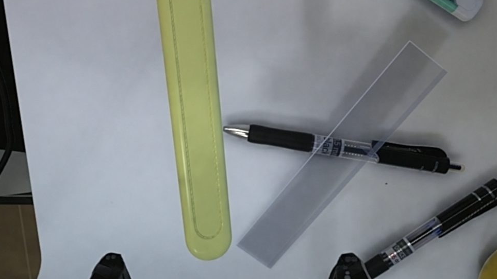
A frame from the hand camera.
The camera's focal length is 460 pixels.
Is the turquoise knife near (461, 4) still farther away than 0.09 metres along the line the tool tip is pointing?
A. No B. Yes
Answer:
B
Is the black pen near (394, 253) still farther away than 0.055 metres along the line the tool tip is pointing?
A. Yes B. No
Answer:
A
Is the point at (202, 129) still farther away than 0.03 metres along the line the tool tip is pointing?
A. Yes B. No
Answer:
A
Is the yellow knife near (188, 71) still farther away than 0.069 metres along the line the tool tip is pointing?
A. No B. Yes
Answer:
A
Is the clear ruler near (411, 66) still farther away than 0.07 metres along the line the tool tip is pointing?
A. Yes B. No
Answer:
A
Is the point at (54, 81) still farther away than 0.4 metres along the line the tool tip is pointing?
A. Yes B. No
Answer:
B
